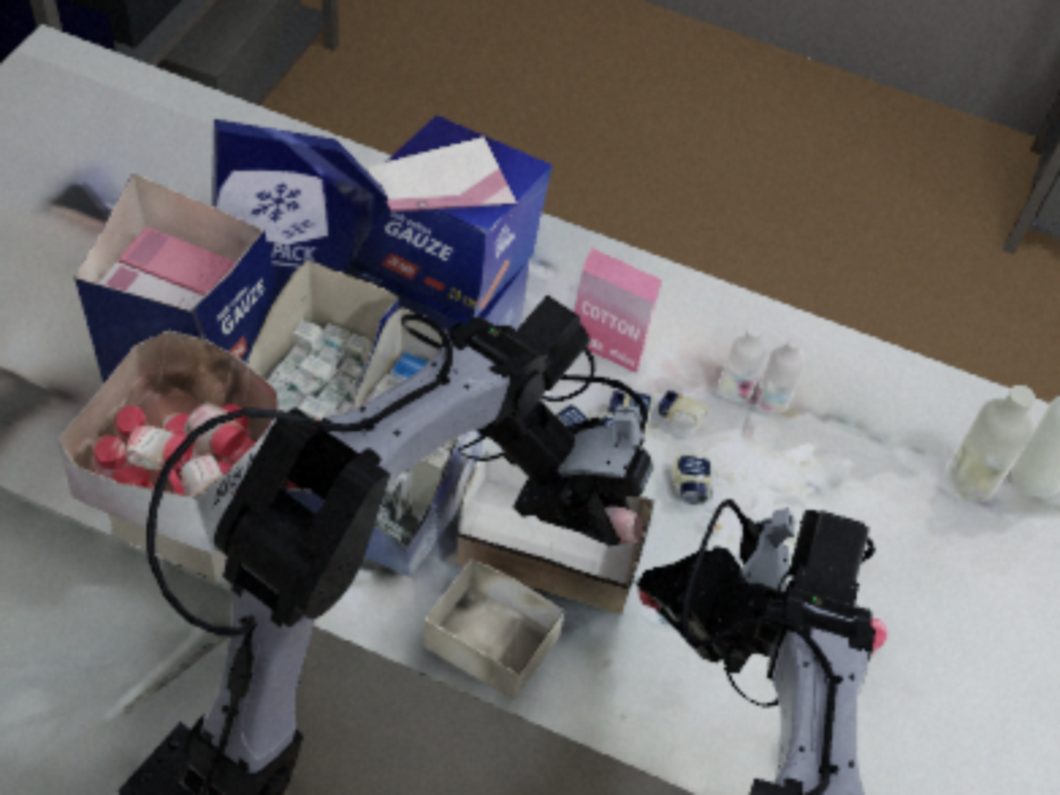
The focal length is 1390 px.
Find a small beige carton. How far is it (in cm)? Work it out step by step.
Position in the image: (519, 630)
Edge pixels: (442, 595), (544, 658)
Apparent size = √((544 - 442)² + (658 - 595)²) = 120 px
Physical size ≈ 11.8 cm
Distance = focal length · physical size / apparent size = 1390 · 11.8 / 120 = 136.7 cm
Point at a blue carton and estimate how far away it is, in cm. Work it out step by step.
Position in the image: (117, 316)
Edge pixels: (84, 257), (254, 339)
Apparent size = √((254 - 84)² + (339 - 257)²) = 189 px
Physical size ≈ 18.2 cm
Distance = focal length · physical size / apparent size = 1390 · 18.2 / 189 = 133.9 cm
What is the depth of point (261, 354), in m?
1.437
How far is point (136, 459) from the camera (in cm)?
126.7
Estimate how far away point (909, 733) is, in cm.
139.2
